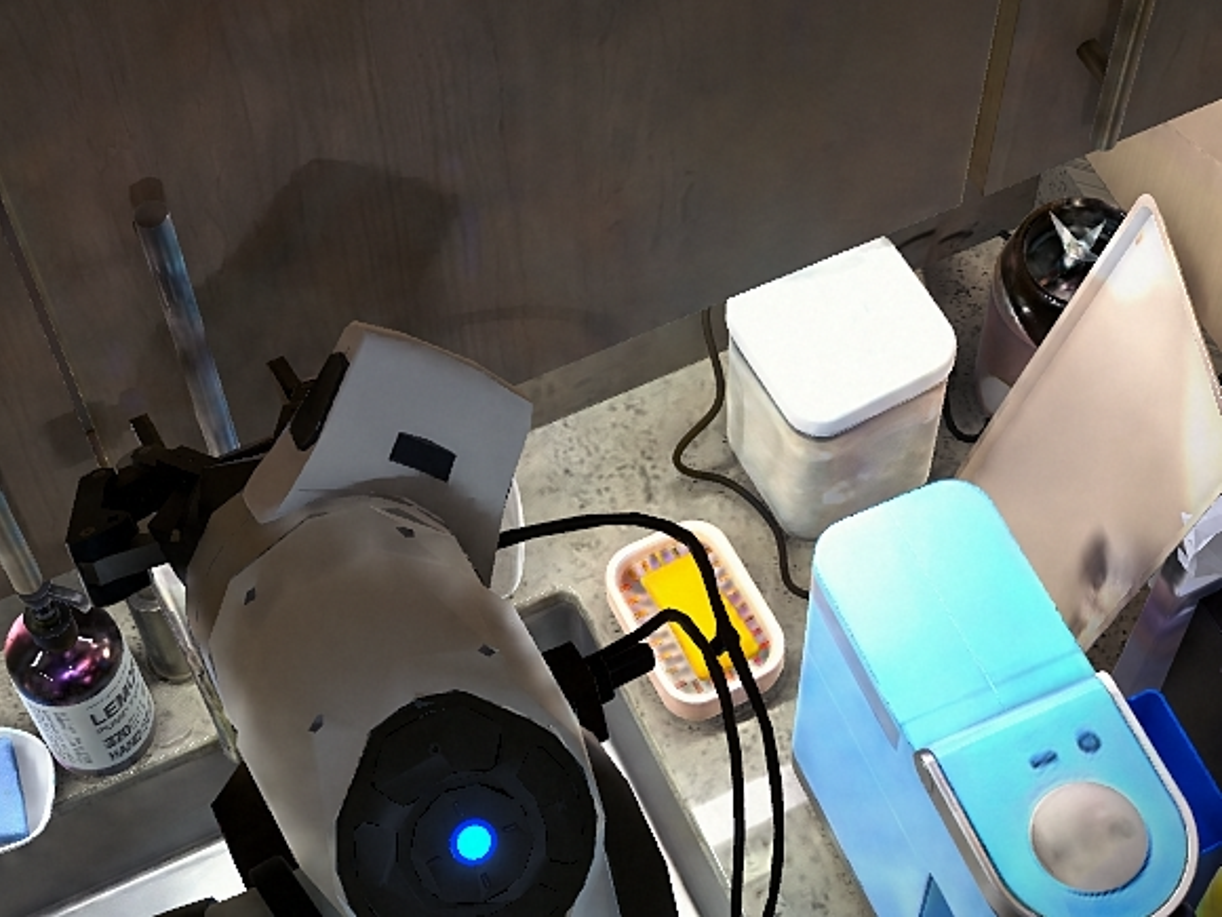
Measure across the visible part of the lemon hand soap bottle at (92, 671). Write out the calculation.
Physical size: about 7.3 cm
Edge pixels: (25, 705), (130, 652)
Size in the image = sqrt((130 - 25)^2 + (705 - 652)^2) = 118 px
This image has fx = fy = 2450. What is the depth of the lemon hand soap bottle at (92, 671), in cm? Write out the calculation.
Distance = focal length * physical size / size in the image = 2450 * 7.3 / 118 = 151.6 cm
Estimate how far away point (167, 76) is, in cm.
81.7
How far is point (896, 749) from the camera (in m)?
1.337
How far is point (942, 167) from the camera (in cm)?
108.9
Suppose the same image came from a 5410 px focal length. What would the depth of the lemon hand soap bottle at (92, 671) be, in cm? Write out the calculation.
Distance = focal length * physical size / size in the image = 5410 * 7.3 / 118 = 334.7 cm
